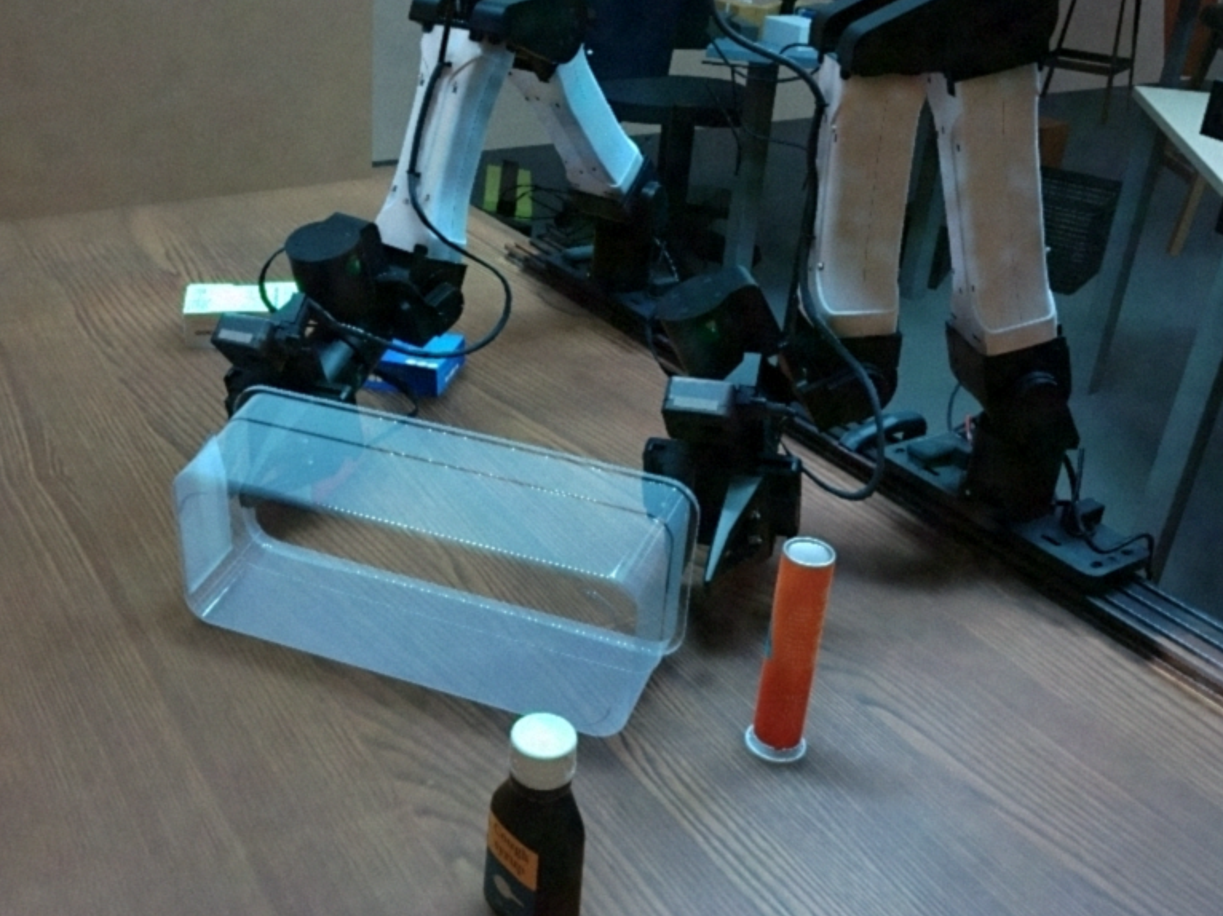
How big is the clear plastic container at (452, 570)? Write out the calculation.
True size ~ 32.3 cm
Edge pixels: (170, 497), (686, 619)
Size in the image = sqrt((686 - 170)**2 + (619 - 497)**2) = 530 px
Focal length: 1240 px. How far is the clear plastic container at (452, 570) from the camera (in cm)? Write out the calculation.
Depth = focal length * true size / size in the image = 1240 * 32.3 / 530 = 75.6 cm
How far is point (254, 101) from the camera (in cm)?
161.3
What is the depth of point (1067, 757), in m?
0.73
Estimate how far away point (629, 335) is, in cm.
127.2
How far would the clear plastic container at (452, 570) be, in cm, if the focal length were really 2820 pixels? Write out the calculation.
Depth = focal length * true size / size in the image = 2820 * 32.3 / 530 = 171.9 cm
